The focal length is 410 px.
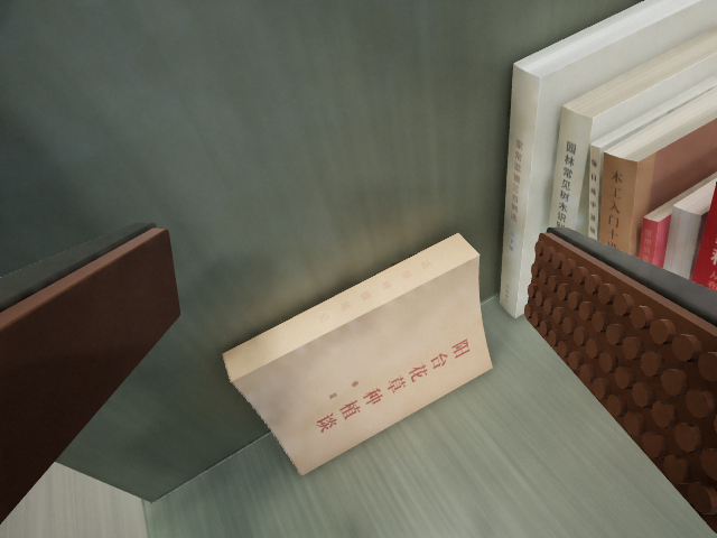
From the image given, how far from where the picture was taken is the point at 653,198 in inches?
10.37

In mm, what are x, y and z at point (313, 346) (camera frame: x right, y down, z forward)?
(-34, 58, 307)

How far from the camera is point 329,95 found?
228 millimetres

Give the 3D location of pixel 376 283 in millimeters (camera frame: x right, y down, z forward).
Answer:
(14, 11, 323)

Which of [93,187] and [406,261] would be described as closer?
[93,187]

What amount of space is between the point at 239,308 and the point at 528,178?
0.771ft

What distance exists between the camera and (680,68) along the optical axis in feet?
0.918

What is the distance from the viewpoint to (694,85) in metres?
0.294

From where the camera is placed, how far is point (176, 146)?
20.5 centimetres

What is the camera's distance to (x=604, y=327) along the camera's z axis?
0.210ft

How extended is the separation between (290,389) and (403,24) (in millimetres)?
262

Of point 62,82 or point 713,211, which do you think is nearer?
point 62,82

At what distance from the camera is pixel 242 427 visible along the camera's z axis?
384 millimetres

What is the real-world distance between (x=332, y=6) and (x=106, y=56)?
104 mm

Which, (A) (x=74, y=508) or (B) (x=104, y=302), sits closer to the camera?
(B) (x=104, y=302)

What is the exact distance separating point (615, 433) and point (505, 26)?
1.088 ft

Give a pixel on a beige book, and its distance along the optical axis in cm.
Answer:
(308, 396), 34.0 cm

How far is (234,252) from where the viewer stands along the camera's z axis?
0.854ft
